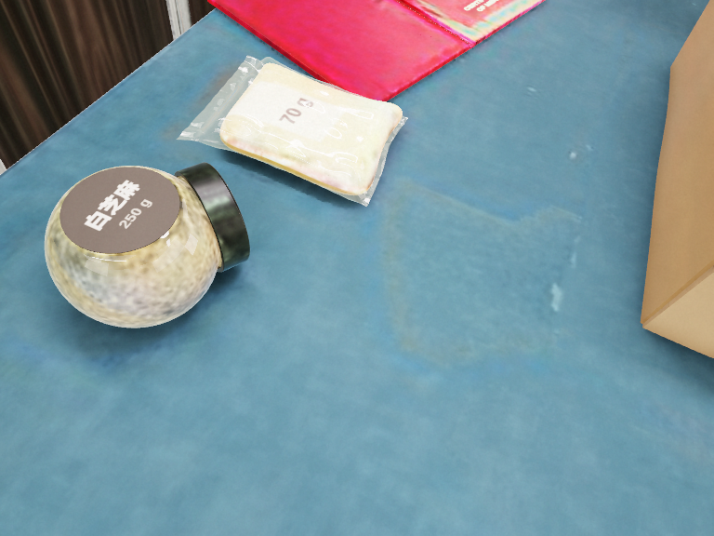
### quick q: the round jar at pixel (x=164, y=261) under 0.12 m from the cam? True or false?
false

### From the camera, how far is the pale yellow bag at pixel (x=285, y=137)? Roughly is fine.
About 0.39 m from the camera.

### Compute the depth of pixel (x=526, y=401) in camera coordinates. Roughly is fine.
Around 0.33 m.

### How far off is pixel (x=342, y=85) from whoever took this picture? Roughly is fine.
Roughly 0.47 m from the viewpoint.

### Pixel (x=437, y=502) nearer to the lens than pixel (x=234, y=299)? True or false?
true

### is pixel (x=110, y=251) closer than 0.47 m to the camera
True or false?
true

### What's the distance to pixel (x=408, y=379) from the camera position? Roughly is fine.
Roughly 0.33 m from the viewpoint.

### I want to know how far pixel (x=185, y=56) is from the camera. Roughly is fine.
Roughly 0.48 m.

